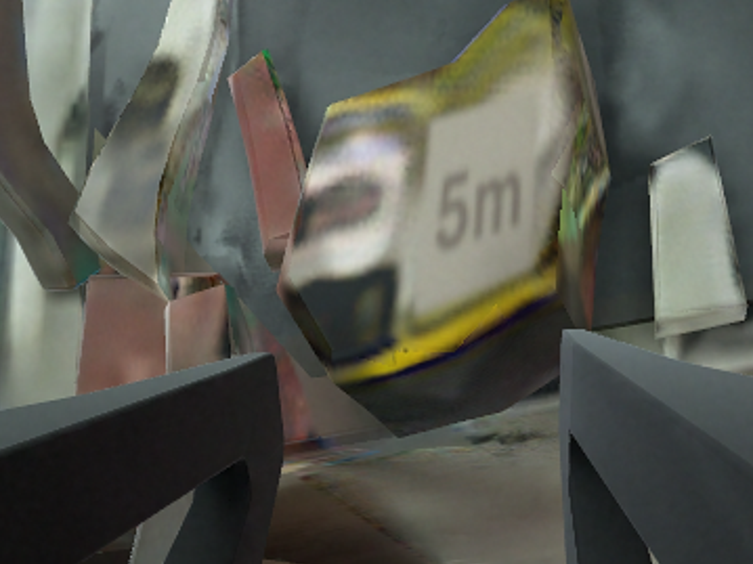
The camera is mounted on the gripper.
Horizontally speaking, is the reddish-pink block at x=273, y=175 right of the tool tip? True or false?
False
In the image from the wrist camera, what shift lines the gripper up on the spot at x=603, y=76?
Right by 0.036 m, then up by 0.012 m
What's the forward offset of the reddish-pink block at x=273, y=175 from the fingertips along the tool axis?
0.112 m
At what distance from the camera does the tape measure appear?
0.184 m
